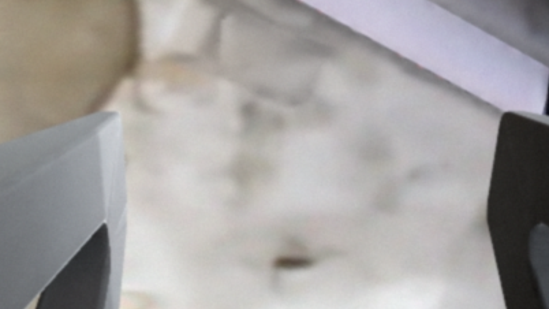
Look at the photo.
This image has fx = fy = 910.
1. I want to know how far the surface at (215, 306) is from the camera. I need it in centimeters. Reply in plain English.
I'd say 24.8 cm.
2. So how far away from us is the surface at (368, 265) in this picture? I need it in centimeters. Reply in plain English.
About 25.1 cm from the camera.
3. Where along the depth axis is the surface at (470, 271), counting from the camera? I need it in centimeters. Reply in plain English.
About 25.4 cm.
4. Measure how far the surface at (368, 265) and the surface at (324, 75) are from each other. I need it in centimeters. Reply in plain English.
~5.3 cm
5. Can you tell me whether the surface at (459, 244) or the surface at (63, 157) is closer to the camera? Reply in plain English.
That's the surface at (63, 157).
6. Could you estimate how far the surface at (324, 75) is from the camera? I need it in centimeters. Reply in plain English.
25.2 cm or so.
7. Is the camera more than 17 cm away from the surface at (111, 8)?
Yes
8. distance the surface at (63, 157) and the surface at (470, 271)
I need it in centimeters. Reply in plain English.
Roughly 19.8 cm.
